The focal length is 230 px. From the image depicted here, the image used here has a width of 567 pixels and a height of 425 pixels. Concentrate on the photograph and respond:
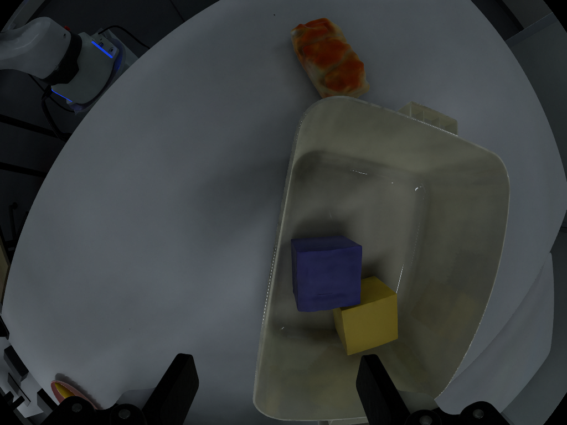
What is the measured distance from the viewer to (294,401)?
15.9cm

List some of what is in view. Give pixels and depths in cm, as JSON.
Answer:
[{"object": "yellow block", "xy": [369, 318], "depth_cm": 20.3}, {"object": "purple cube", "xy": [314, 275], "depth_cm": 20.1}]

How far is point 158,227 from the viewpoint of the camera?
257mm

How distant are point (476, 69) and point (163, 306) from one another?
0.630 meters

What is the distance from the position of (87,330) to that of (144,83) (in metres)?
0.416

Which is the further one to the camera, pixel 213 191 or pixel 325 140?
pixel 213 191

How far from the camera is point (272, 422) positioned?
0.284 metres

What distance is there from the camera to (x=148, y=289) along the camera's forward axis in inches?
10.32

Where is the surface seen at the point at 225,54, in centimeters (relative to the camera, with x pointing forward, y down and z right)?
(24.4, -20.4, -7.5)

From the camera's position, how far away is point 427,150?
16.4 centimetres

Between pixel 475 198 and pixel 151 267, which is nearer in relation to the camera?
pixel 475 198

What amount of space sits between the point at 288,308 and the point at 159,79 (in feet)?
1.119

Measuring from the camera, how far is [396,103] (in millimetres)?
254

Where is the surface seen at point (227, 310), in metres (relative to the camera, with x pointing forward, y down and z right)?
(0.266, 0.123, -0.070)

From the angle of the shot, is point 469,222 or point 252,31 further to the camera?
point 252,31

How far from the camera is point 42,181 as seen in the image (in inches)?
37.91

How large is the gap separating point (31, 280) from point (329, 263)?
569mm

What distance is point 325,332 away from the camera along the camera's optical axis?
0.873ft
